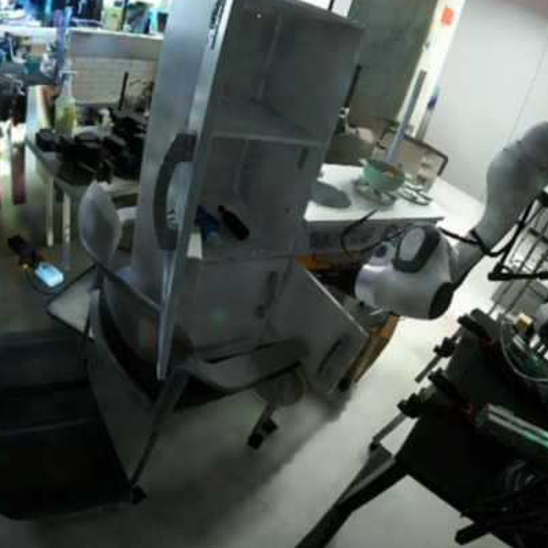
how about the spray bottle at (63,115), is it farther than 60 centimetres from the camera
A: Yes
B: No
A

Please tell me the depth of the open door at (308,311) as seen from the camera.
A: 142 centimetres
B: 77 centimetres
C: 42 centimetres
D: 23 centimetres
B

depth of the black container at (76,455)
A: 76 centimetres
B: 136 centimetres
A

